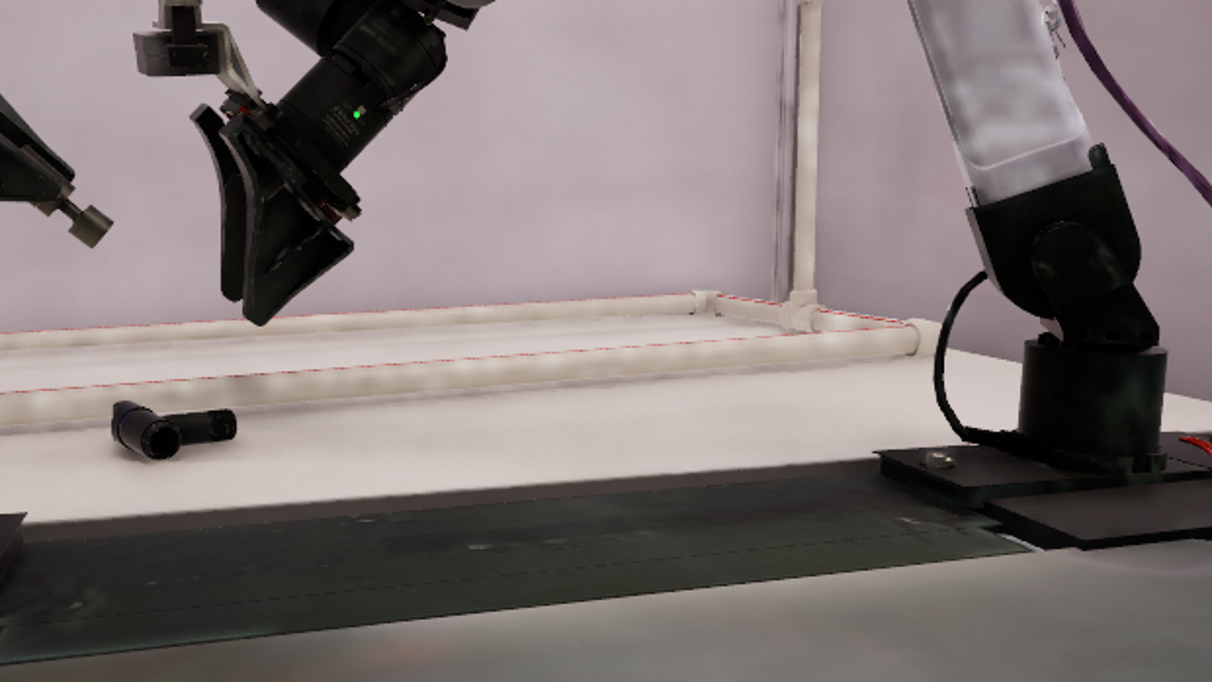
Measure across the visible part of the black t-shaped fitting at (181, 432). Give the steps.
True span ≈ 7.3 cm
Edge pixels: (111, 427), (234, 437)
Apparent span = √((234 - 111)² + (437 - 427)²) = 123 px
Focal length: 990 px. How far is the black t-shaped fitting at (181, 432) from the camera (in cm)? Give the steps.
Distance = focal length × true span / apparent span = 990 × 7.3 / 123 = 58.8 cm
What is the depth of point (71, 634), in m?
0.34
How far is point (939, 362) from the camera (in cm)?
51.8
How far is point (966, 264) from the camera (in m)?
1.02
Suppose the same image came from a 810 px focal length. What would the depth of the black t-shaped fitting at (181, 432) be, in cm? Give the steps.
Distance = focal length × true span / apparent span = 810 × 7.3 / 123 = 48.1 cm
